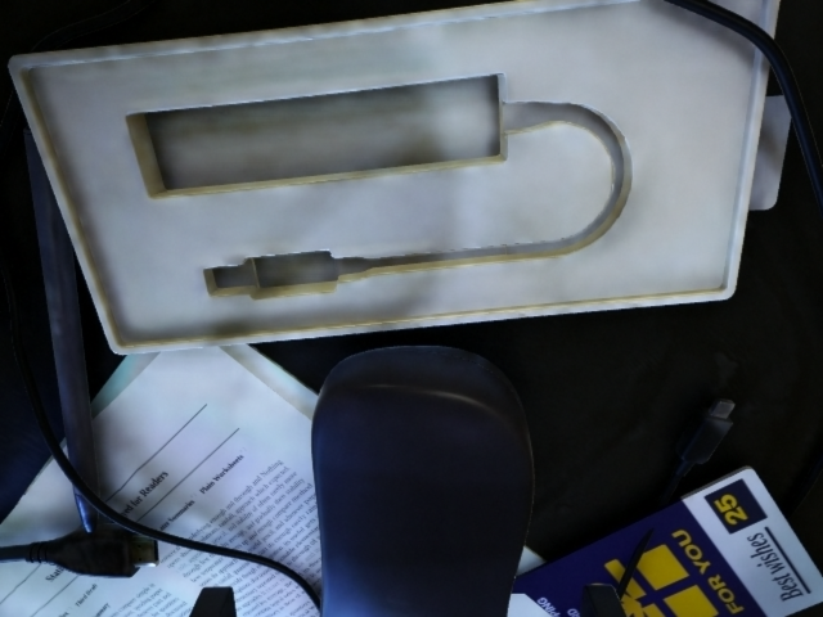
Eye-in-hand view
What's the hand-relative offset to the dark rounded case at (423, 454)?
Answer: 5mm to the right, 21mm up, 29mm forward
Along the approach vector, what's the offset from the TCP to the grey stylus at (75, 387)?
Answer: 58mm
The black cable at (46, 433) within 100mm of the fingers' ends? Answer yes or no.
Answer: no
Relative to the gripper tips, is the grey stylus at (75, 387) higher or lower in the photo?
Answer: higher
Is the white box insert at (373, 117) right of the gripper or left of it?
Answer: left
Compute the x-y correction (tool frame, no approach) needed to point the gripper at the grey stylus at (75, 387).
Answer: 122mm to the left, 32mm up
